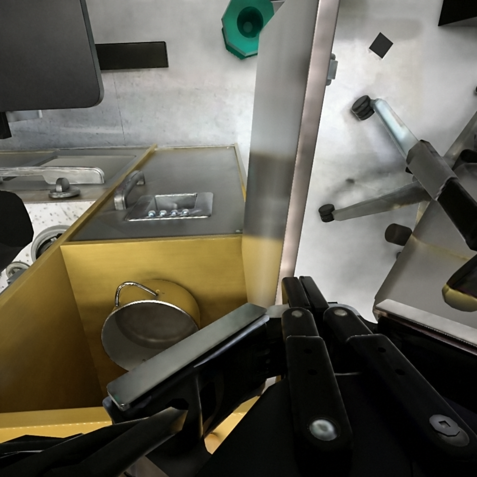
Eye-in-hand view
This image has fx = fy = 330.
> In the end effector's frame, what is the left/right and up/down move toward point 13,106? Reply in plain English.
You'd go 30.0 centimeters to the left and 11.7 centimeters up.
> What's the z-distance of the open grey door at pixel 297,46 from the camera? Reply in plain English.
16.2 centimeters from the camera.
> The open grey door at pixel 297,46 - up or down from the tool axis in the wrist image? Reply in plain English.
Move up in the image.
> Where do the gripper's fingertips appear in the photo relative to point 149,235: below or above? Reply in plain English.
In the photo, the gripper's fingertips are below point 149,235.
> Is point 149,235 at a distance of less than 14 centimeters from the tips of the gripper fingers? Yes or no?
no
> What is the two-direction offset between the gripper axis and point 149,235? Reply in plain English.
The alignment correction needed for point 149,235 in the gripper's own frame is 15.3 centimeters to the left and 5.2 centimeters down.
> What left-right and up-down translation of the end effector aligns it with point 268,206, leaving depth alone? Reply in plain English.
Shift 0.9 centimeters to the left and 3.2 centimeters up.
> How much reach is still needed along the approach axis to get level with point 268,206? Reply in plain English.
That'd be 7.1 centimeters.
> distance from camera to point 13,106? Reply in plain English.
Somewhere near 40.0 centimeters.
